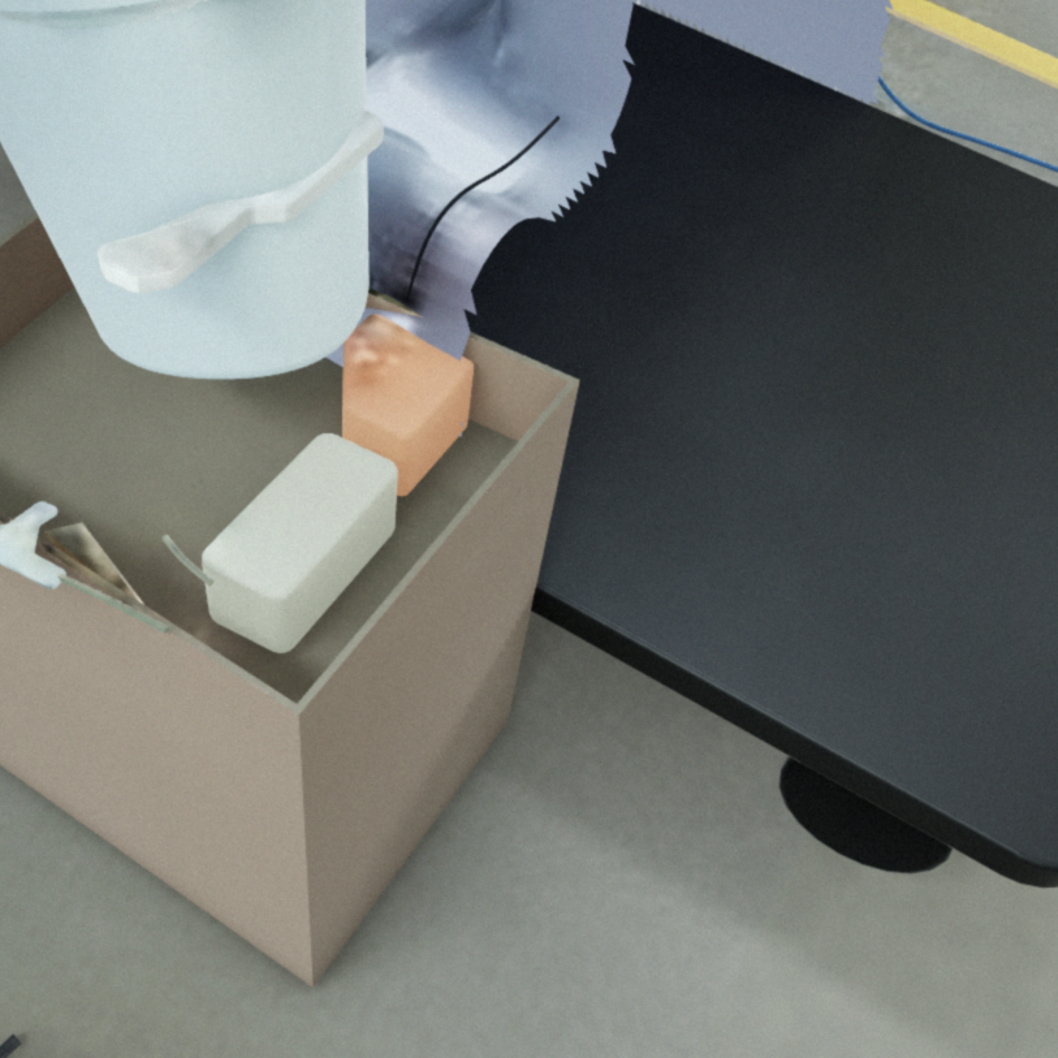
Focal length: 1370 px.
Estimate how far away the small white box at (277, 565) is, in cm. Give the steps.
Real size ≈ 11.1 cm
Opposite edges: (224, 627), (375, 452)
Size in the image = sqrt((375 - 224)^2 + (627 - 452)^2) = 231 px
Distance from the camera = focal length * real size / size in the image = 1370 * 11.1 / 231 = 65.8 cm
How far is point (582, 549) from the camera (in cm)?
86.3
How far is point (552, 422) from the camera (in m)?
0.686
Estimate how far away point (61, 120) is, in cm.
54.6
